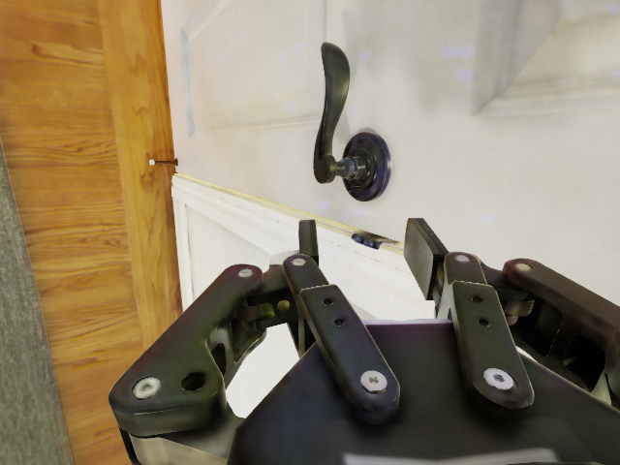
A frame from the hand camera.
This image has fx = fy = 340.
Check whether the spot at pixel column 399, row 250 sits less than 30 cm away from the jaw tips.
Yes
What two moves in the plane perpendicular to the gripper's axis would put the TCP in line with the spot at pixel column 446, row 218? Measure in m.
Aligning the claw with the spot at pixel column 446, row 218 in the gripper's own frame takes 0.080 m to the right and 0.028 m down.
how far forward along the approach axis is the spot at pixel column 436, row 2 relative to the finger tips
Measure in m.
Close to 0.139 m.
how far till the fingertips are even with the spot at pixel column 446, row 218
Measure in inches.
Around 3.4 in forward.
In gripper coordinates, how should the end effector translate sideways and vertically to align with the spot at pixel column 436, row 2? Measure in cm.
It's 6.8 cm to the right and 11.8 cm up.
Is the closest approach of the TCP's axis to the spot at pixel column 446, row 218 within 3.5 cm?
No
